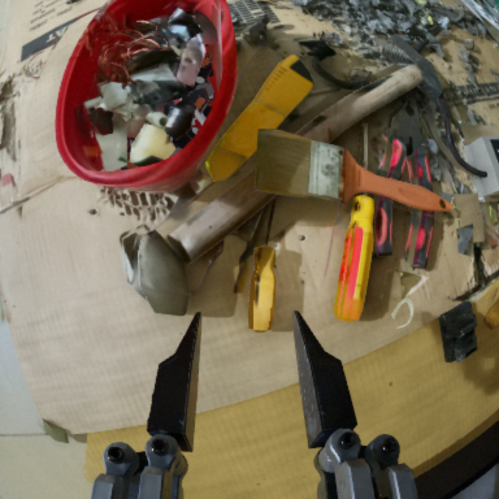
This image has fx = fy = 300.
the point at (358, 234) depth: 22 cm.
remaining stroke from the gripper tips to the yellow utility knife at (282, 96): 19 cm.
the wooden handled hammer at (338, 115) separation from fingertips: 20 cm.
